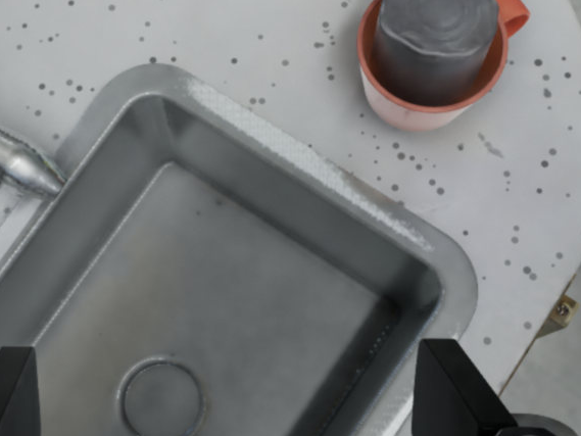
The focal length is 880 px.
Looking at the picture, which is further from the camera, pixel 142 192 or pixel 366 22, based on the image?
pixel 142 192

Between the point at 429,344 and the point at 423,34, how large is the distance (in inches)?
7.16

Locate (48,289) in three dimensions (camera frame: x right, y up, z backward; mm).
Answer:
(-117, -34, -415)

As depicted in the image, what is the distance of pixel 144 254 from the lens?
44.1 centimetres

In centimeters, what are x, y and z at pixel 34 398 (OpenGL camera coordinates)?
(-5.0, -3.6, -16.9)

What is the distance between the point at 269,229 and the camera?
0.445 m

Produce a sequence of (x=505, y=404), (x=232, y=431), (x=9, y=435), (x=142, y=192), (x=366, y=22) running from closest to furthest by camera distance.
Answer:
(x=9, y=435)
(x=366, y=22)
(x=232, y=431)
(x=142, y=192)
(x=505, y=404)

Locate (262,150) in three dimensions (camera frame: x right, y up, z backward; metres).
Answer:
(-0.012, 0.029, -0.381)

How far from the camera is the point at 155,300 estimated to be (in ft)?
1.428

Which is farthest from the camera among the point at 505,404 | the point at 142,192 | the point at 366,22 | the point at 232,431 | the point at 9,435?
the point at 505,404

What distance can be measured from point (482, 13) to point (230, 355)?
0.199 m

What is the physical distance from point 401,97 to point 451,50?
0.039 metres

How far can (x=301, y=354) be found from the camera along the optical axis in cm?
43.0

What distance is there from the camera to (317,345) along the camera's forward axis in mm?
431

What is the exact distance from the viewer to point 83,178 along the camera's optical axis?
385 mm

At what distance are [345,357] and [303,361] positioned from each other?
20 millimetres

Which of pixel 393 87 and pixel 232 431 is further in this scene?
pixel 232 431

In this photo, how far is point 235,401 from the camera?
1.390 ft

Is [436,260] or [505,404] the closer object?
[436,260]

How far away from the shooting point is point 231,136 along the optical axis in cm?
38.3

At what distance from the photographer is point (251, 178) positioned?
409 millimetres

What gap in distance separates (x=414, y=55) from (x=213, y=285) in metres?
0.166

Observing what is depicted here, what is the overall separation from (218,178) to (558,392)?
0.597 meters
